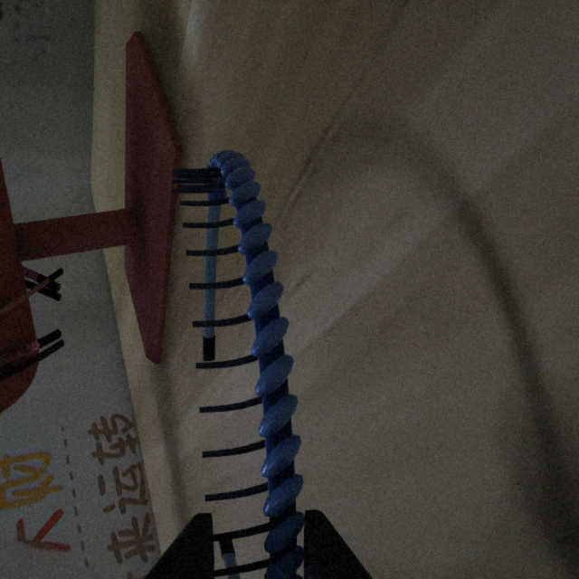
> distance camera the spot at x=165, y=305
~45.9 cm
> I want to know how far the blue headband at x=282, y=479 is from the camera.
~10.9 cm
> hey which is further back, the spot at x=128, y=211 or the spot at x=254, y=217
the spot at x=128, y=211
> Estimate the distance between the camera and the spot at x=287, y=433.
~10.9 cm
